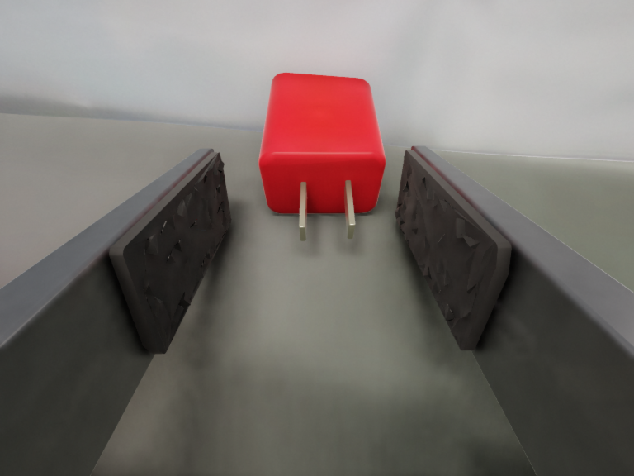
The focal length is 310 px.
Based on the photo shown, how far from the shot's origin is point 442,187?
0.062 metres

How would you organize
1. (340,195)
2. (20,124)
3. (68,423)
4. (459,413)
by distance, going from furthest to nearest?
1. (20,124)
2. (340,195)
3. (459,413)
4. (68,423)

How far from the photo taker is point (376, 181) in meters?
0.090

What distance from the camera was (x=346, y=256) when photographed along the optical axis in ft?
0.305

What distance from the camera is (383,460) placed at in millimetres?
63

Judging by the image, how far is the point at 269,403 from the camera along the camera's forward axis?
0.070 m

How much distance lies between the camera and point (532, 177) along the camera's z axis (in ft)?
0.369

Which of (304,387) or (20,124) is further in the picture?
(20,124)

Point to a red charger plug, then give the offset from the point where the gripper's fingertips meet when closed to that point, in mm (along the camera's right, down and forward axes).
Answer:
(324, 127), offset (3, -17, -4)

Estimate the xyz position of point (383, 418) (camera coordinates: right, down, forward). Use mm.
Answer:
(15, 40, 68)

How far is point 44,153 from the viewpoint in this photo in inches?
4.85

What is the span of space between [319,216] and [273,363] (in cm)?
4.8

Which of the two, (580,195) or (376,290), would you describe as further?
(580,195)

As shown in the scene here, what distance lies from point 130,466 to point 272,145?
0.262 ft

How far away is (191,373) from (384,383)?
0.046 meters

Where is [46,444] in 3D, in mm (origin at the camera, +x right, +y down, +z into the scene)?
(-29, 22, 33)

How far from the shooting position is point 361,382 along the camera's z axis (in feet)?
0.237

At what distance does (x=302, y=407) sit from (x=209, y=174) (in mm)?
60
